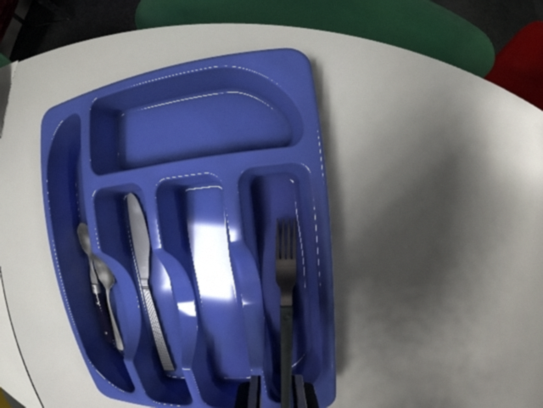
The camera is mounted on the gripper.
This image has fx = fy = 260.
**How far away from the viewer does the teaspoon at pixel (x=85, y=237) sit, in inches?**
9.4

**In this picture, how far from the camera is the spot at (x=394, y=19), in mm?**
241

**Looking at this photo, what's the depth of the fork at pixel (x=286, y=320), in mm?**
219

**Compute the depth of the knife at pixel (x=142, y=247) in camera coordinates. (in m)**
0.238

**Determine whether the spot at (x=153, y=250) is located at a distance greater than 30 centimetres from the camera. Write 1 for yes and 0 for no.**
0

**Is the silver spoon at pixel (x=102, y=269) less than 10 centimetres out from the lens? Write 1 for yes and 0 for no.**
0

